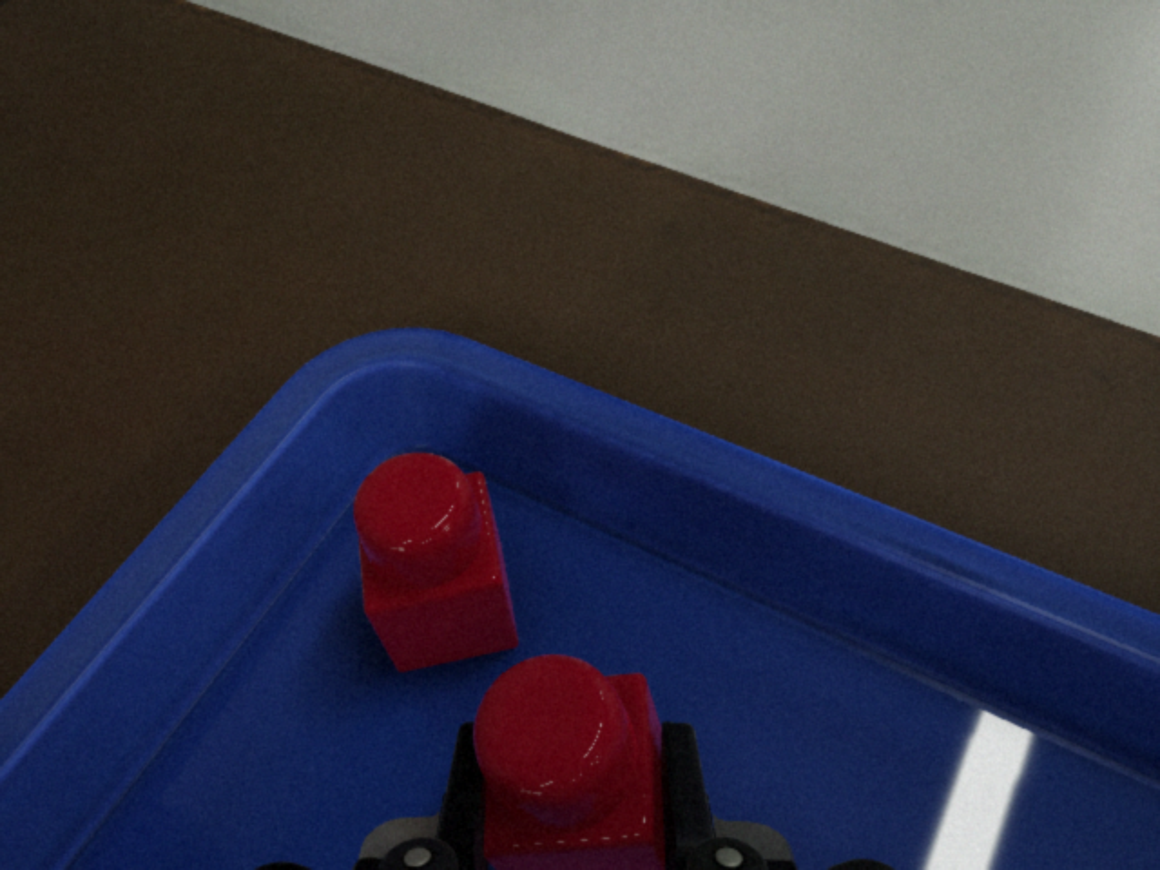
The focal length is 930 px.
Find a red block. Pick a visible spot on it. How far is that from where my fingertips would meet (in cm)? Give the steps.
Where the fingertips would meet: pixel (576, 760), depth ≈ 18.7 cm
Red block: pixel (421, 524), depth ≈ 19.7 cm
Ahead = object depth − fingertip depth = 19.7 − 18.7 = 1.0 cm
Right of the fingertips ≈ -3.3 cm
Down from the fingertips ≈ -4.7 cm
Straight-line distance = √(ahead² + right² + down²) = √(1.0² + (-3.3)² + (-4.7)²) = 5.8 cm
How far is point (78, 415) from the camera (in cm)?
29.7
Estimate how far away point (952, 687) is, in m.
0.230
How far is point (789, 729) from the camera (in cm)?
22.6
